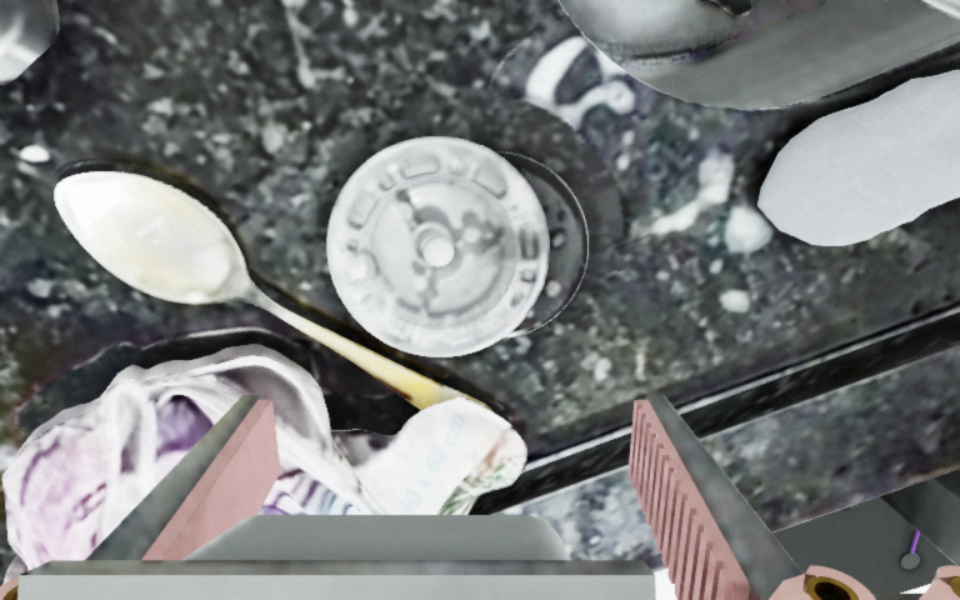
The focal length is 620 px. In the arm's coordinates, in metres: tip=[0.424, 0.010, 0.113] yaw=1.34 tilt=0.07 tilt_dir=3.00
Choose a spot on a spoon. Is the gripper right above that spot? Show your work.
Spoon: at (186, 244)
Where the gripper would land: (464, 329)
Gap right in the picture ~ -0.103 m
Gap up in the picture ~ 0.028 m
Picture right, in the arm's axes = (cos(yaw), sin(yaw)) = (cos(1.34), sin(1.34)) = (0.229, 0.973)
Picture up, in the arm's axes = (-sin(yaw), cos(yaw)) = (-0.973, 0.229)
Move = gap right * picture right + gap up * picture up = -0.103 * (0.229, 0.973) + 0.028 * (-0.973, 0.229) = (-0.051, -0.094) m
New position = tip + move = (0.424, 0.010) + (-0.051, -0.094) = (0.373, -0.084) m
Distance to move = sqrt((-0.051)**2 + (-0.094)**2) = 0.107 m
Lined up (within 0.02 m)? 0.107 >= 0.02, so no
